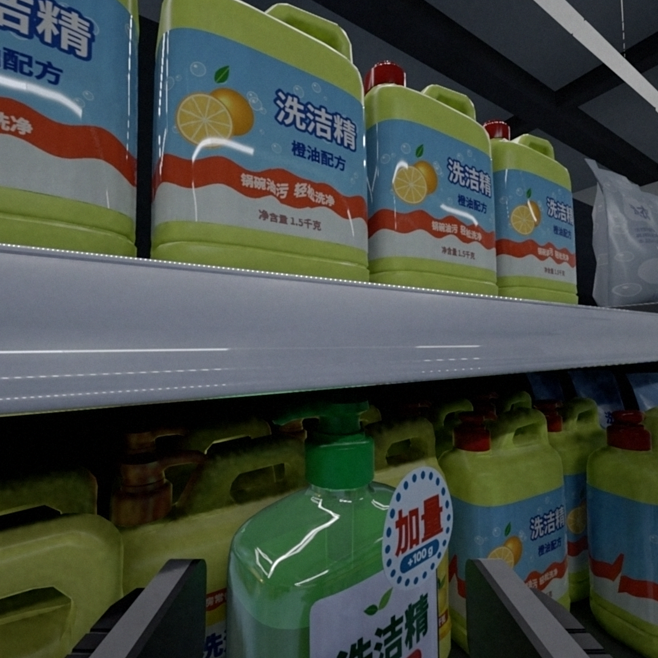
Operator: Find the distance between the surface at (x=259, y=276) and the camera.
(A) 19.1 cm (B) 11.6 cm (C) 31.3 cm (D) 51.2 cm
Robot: B
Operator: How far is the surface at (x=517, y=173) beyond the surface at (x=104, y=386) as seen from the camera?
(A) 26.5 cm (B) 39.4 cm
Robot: A
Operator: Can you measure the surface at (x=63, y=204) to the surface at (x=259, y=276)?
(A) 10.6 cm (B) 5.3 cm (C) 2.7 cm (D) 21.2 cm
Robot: A
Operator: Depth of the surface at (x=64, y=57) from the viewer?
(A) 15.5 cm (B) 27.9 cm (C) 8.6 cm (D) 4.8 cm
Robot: A
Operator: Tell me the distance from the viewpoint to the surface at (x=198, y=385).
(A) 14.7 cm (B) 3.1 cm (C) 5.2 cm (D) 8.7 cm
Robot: D
